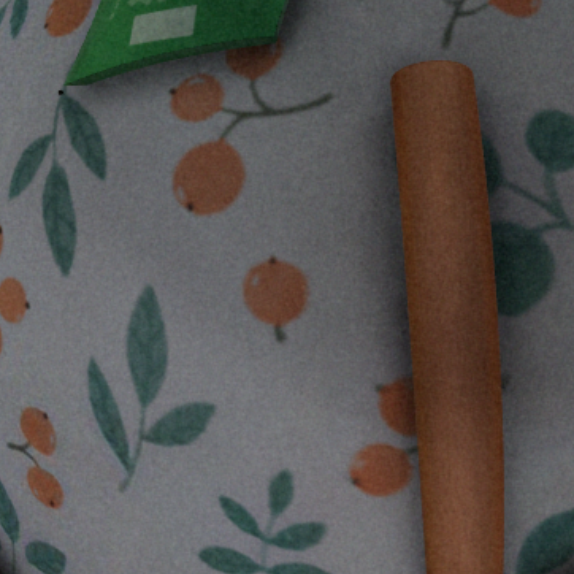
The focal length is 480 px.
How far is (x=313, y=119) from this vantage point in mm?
161

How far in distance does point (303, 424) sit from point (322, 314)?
0.04 metres

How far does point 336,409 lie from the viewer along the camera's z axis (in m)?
0.16

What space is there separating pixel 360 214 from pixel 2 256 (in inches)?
6.58

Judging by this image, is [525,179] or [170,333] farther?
[170,333]

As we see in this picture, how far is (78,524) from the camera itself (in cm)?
20.0

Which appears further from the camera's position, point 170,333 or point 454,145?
point 170,333

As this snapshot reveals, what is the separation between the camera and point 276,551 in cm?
17.1

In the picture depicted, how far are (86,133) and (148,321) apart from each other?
0.275 ft

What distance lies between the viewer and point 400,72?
13.1cm

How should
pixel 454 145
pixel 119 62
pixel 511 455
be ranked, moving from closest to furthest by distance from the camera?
pixel 454 145, pixel 511 455, pixel 119 62

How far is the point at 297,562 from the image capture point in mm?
169

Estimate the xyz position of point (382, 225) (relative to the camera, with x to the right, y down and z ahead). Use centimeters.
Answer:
(3.1, -2.0, 15.6)

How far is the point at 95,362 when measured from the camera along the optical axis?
0.623 feet

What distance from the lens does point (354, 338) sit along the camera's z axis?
6.27 inches

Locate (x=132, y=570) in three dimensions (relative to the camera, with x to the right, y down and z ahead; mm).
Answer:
(-78, 128, 193)

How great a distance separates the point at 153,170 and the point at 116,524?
0.496 ft
